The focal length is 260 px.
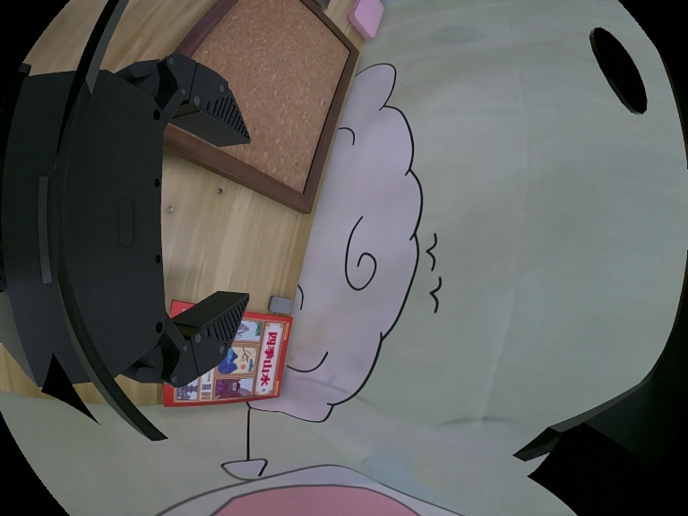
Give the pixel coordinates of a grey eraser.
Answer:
(274, 305)

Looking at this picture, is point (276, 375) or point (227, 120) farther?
point (276, 375)

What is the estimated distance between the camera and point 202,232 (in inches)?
11.39

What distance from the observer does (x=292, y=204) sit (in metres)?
0.38

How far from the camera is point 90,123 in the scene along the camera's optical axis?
0.03m

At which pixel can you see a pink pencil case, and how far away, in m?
(365, 15), 0.435 m

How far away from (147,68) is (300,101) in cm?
34.3

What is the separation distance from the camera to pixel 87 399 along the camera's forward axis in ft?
0.54

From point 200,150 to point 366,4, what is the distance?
589mm

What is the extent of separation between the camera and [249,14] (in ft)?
0.81

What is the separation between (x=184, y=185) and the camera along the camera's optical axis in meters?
0.26

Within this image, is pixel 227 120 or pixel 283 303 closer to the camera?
pixel 227 120

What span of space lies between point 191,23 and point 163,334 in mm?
383

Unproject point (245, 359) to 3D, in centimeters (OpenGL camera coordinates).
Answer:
(-14.6, -15.2, -34.8)

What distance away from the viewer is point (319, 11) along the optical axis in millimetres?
336

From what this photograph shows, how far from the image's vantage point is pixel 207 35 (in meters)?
0.21

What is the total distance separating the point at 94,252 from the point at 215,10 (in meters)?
0.39

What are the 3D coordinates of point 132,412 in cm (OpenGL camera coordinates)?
(-1.3, -0.9, -1.0)

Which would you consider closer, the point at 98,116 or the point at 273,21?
the point at 98,116
